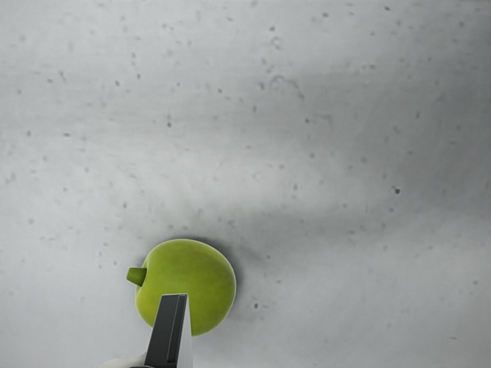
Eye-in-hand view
Q1. Quick sanity check: is the surface at [120, 204] closer than 30 cm to the end effector tips? True or false?
A1. True.

Q2. Which direction and how far sideways to align the fingertips with the surface at [444, 88]? Measure in centimeters.
A2. Right: 8.8 cm.

Q3. Looking at this frame, should the TCP go left to align with the surface at [134, 74]? True or false?
A3. True.

Q4. would 40 cm of forward travel leave the gripper short of the surface at [134, 74]
True or false?
A4. False.

